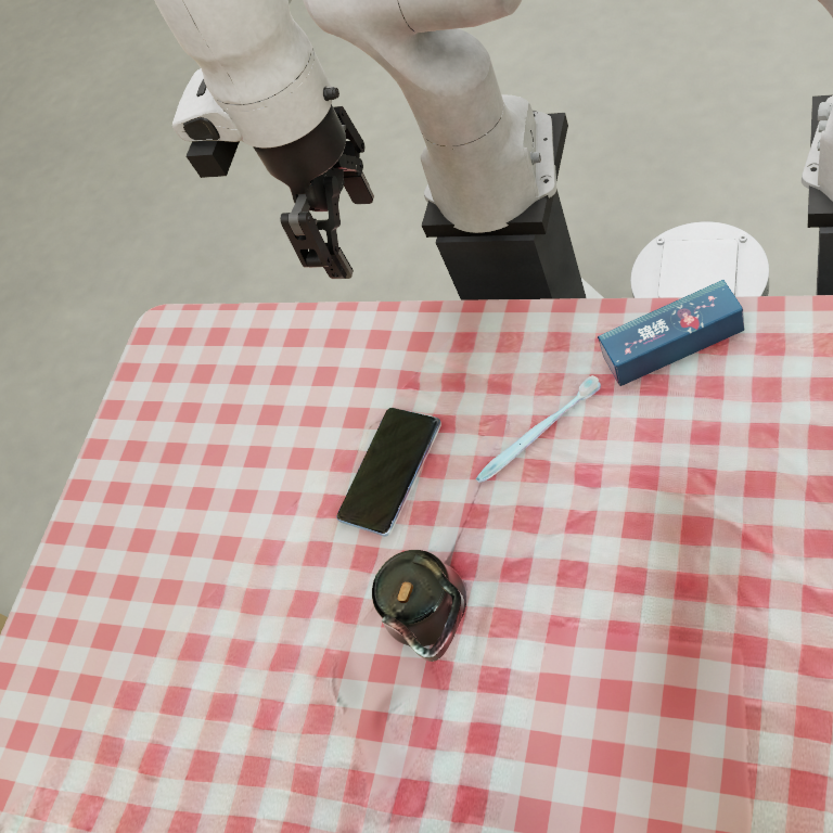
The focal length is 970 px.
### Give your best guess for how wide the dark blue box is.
6.5 centimeters

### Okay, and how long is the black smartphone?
15.7 centimeters

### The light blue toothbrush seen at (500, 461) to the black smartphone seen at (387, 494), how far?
13.7 centimeters

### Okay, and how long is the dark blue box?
16.3 centimeters

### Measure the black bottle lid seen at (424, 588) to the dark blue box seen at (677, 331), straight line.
40.3 centimeters

